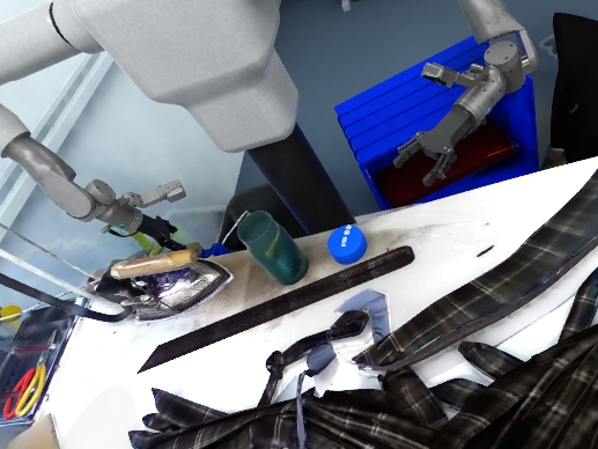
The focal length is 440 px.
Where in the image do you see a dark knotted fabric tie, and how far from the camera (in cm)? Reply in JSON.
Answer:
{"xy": [356, 322], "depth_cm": 73.5}

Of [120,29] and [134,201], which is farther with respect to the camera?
[134,201]

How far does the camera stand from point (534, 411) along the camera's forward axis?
48.0 centimetres

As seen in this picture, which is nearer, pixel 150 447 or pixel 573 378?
pixel 573 378

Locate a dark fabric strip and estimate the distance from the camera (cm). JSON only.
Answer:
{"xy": [314, 293], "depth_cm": 82.9}

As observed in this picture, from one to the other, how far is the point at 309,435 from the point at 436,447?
0.188 metres

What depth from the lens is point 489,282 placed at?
641mm

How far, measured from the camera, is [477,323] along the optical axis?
63.0 cm

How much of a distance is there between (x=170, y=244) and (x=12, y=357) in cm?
41.5

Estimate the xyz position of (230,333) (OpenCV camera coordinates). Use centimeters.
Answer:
(-12.4, 20.5, 86.3)

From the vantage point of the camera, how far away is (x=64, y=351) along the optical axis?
1.051 meters

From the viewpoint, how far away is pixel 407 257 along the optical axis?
2.557 feet

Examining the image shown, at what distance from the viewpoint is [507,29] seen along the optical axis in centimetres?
72.7

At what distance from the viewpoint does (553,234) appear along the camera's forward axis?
2.092ft

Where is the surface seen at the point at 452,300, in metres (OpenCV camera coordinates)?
(0.232, 0.114, 0.646)

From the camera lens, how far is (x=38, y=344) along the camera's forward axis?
44.42 inches

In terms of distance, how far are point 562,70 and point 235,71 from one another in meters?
1.442

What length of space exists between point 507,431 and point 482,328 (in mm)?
179

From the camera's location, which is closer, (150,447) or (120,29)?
(120,29)

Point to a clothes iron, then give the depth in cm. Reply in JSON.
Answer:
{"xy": [168, 280], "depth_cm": 98.2}
